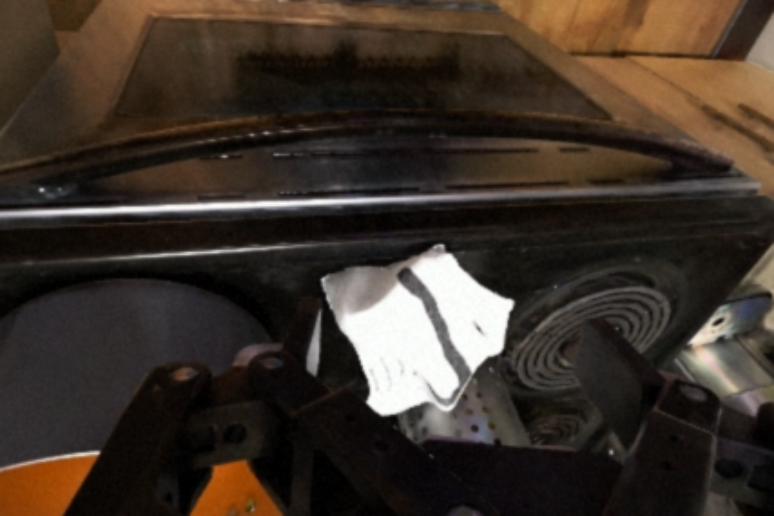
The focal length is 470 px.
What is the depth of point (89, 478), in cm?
7.5
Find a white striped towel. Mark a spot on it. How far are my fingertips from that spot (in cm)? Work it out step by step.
Where the fingertips would meet: pixel (443, 317), depth ~ 17.0 cm
White striped towel: pixel (410, 346), depth ~ 34.0 cm
Forward = object depth - fingertip depth = 34.0 - 17.0 = 17.0 cm
Right of the fingertips ~ 0.3 cm
Down from the fingertips ~ 6.0 cm
Total distance = sqrt(forward**2 + right**2 + down**2) = sqrt(17.0**2 + 0.3**2 + 6.0**2) = 18.0 cm
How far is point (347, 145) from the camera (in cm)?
47.1
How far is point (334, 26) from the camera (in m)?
0.772
